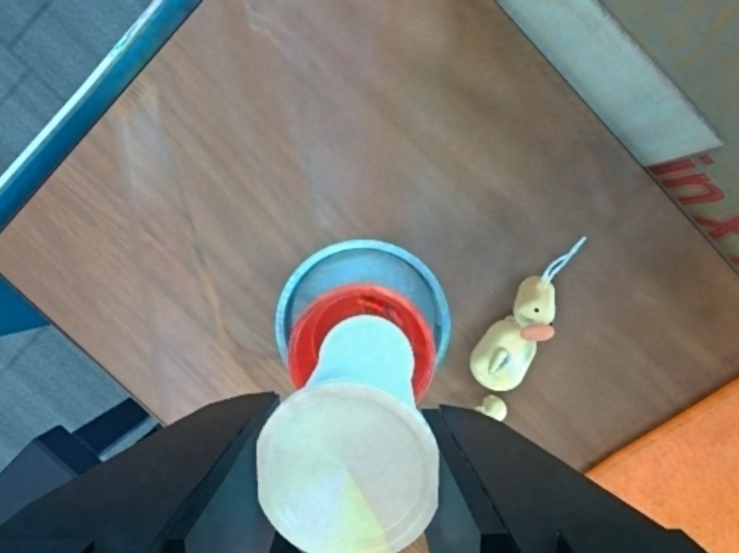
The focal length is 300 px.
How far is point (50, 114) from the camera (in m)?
0.854
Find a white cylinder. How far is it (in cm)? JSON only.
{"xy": [354, 438], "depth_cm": 4.7}
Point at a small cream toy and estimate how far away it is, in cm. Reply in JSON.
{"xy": [505, 347], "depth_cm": 16.8}
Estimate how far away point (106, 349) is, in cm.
19.4
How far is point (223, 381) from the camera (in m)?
0.196
